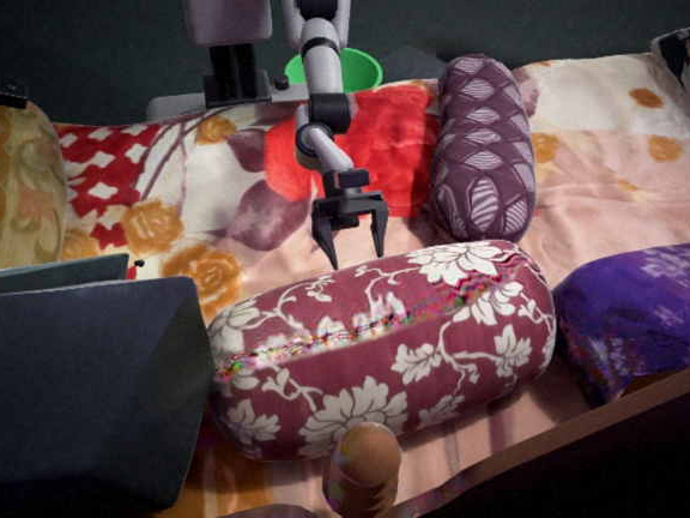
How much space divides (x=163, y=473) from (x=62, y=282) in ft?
0.826

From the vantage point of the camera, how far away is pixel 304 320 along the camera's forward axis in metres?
0.871

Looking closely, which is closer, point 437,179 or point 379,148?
point 437,179

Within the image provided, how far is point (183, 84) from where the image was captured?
2.267 meters

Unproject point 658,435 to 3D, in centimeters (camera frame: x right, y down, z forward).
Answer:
(35.0, 19.8, 77.7)

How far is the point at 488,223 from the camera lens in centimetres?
109.9

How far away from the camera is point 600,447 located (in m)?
0.767

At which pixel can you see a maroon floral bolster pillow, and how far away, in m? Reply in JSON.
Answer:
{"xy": [410, 348], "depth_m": 0.864}

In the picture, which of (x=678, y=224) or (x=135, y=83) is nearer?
(x=678, y=224)

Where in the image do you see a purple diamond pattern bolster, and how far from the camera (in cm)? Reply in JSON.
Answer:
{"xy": [485, 168], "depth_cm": 115.7}

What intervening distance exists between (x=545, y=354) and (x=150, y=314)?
0.502m

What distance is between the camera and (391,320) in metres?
0.872

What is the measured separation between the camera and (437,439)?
96.7 cm

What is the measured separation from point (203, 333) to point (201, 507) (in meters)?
0.240

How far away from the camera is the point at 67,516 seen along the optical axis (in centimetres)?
84.0

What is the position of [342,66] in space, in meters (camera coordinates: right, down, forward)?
(-0.009, -0.598, 2.221)

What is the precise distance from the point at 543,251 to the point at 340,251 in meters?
0.344

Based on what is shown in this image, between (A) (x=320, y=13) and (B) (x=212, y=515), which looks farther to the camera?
(A) (x=320, y=13)

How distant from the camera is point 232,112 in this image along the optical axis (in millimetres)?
1451
